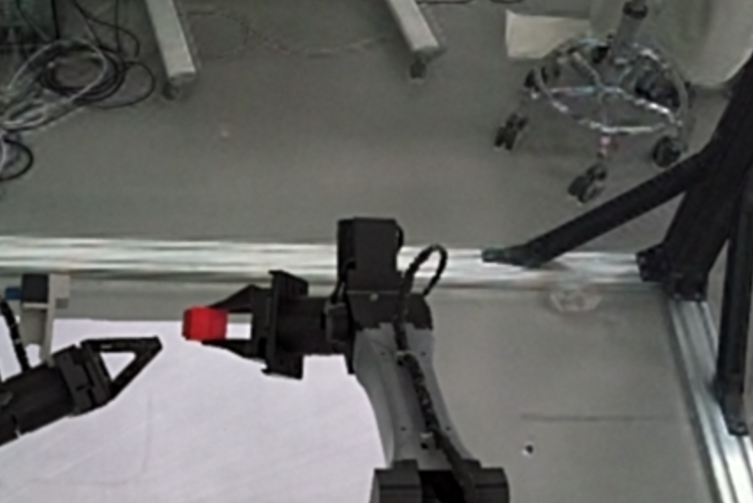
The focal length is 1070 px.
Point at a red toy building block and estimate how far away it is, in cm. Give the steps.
Location: (198, 329)
Endpoints: (182, 324), (227, 324)
Size in the image = 227 − 182 = 45 px
Real size ≈ 4.5 cm
Depth = focal length × real size / size in the image = 1070 × 4.5 / 45 = 107.0 cm
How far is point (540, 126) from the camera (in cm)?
261.0
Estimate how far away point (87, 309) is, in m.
2.13
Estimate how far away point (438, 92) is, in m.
2.67
